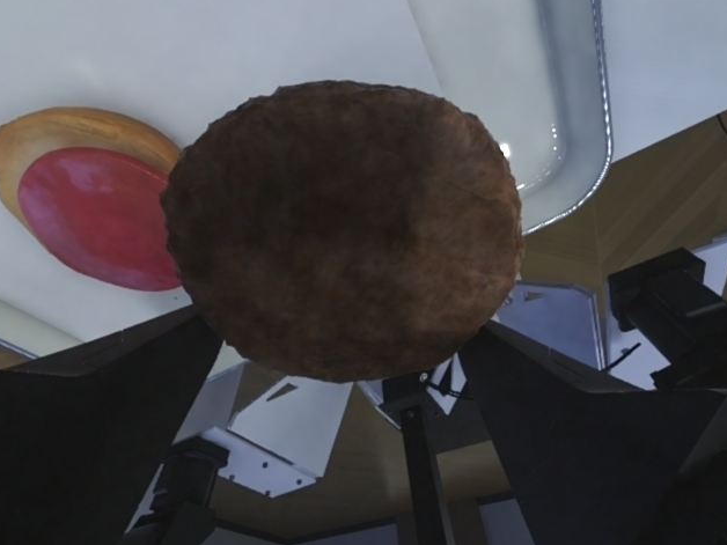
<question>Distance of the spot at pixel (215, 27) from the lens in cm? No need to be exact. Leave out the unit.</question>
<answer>13</answer>
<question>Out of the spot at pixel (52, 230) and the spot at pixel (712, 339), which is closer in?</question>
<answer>spot at pixel (52, 230)</answer>
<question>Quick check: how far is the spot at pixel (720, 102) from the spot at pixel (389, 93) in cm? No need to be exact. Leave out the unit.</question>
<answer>21</answer>
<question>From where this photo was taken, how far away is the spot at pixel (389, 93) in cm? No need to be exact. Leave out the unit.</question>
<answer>6</answer>
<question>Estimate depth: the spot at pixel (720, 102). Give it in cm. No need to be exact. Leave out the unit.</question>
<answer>16</answer>
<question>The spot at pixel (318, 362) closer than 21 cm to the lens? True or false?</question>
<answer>true</answer>
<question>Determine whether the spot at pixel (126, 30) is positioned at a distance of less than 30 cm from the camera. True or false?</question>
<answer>true</answer>
